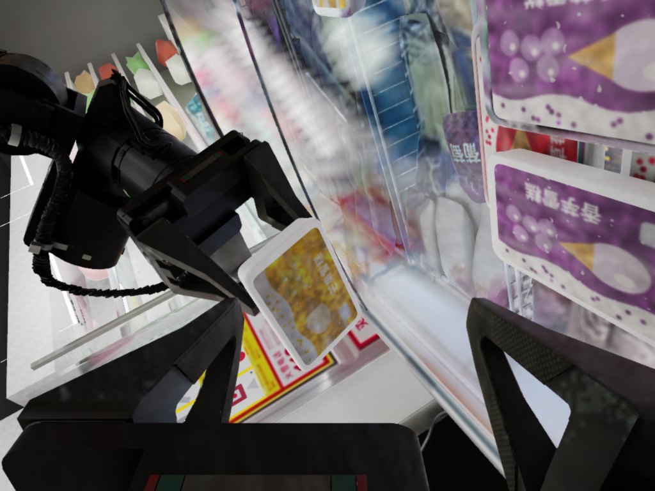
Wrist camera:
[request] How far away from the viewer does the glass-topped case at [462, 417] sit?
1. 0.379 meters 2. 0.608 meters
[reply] 2. 0.608 meters
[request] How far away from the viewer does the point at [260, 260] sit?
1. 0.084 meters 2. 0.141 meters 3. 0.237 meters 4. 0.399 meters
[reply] 3. 0.237 meters
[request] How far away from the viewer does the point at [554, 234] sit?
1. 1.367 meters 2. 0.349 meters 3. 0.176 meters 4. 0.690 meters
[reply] 3. 0.176 meters
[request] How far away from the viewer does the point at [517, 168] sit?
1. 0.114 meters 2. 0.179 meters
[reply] 2. 0.179 meters
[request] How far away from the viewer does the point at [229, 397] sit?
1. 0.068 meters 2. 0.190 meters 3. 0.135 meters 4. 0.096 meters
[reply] 3. 0.135 meters
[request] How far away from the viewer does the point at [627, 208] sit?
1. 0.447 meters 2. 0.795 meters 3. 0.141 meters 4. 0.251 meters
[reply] 3. 0.141 meters
